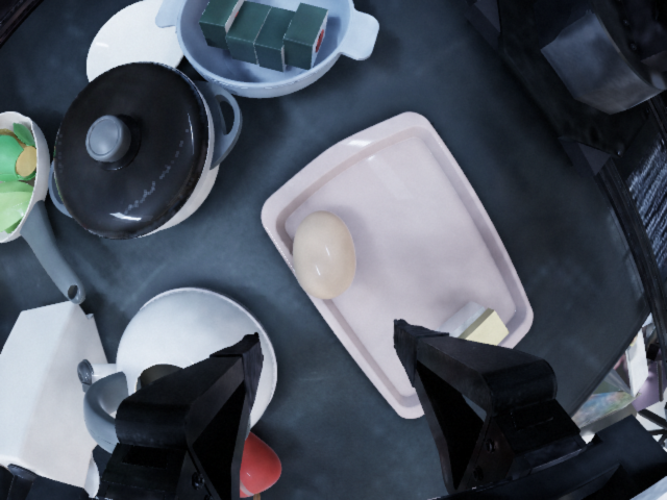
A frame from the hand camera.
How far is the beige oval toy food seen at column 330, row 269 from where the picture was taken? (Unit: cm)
21.0 centimetres
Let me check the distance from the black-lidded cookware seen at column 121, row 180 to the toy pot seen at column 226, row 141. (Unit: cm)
6.8 centimetres
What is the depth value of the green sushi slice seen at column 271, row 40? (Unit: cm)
20.0 centimetres
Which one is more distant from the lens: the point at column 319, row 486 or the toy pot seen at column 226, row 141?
The point at column 319, row 486
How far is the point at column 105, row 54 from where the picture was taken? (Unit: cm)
21.9 centimetres
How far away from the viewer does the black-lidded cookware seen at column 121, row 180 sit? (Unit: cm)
17.0 centimetres
